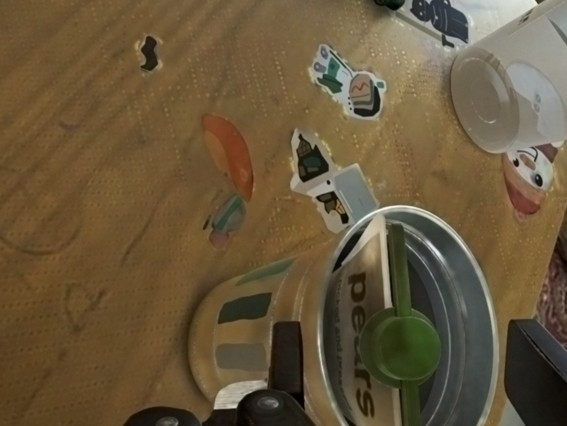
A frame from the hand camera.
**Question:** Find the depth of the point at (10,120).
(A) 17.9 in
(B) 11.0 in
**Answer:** B

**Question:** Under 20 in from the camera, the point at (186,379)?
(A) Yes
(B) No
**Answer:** A

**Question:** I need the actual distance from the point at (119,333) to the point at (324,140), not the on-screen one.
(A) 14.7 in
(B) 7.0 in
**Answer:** B

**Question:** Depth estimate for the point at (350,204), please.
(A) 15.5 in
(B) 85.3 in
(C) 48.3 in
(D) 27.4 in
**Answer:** A

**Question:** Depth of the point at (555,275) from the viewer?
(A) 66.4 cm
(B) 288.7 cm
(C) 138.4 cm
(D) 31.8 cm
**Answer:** C

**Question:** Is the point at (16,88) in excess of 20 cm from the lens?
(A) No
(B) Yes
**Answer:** B

